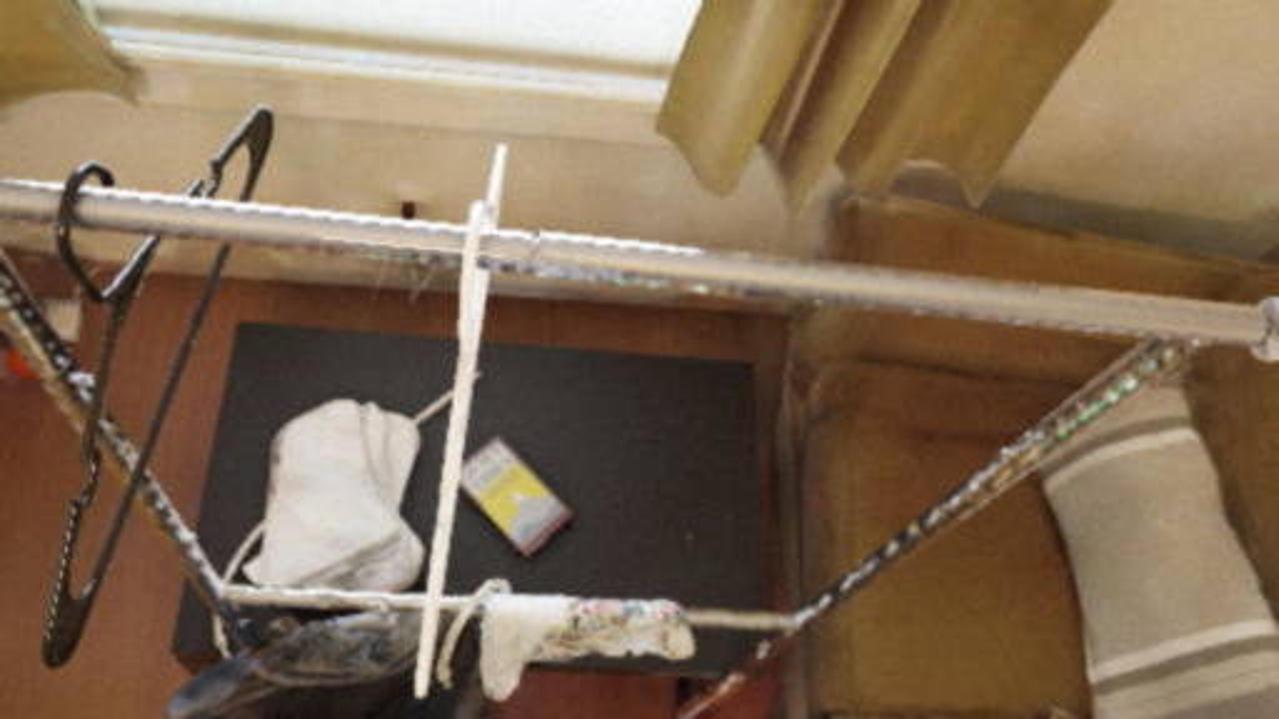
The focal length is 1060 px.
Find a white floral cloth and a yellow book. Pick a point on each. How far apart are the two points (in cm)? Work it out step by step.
White floral cloth: at (540, 617), depth ≈ 125.0 cm
Yellow book: at (520, 523), depth ≈ 170.6 cm
Difference across the image ≈ 8.5 cm
Depth difference = 170.6 − 125.0 = 45.6 cm
Straight-line distance = √(difference across the image² + depth difference²) = √(8.5² + 45.6²) = 46.4 cm
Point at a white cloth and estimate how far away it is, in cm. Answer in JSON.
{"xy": [350, 540], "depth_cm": 160.7}
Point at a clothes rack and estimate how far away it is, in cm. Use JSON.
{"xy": [918, 295], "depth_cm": 59.4}
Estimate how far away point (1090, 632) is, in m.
1.77
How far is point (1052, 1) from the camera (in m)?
1.50
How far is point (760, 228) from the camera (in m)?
2.24
